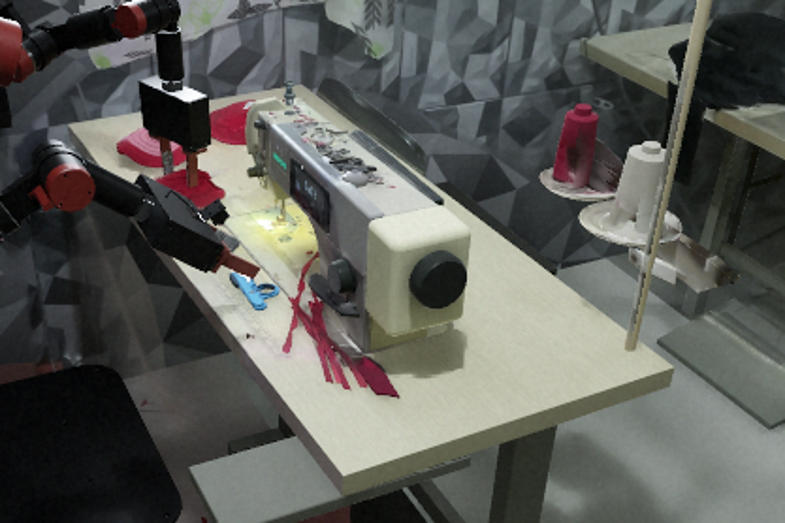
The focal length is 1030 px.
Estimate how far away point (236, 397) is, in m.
2.651
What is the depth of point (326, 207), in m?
1.458
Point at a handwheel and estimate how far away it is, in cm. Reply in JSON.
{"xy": [430, 281], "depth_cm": 130.9}
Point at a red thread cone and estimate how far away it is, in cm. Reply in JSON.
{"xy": [571, 149], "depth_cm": 152.8}
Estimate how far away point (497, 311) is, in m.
1.581
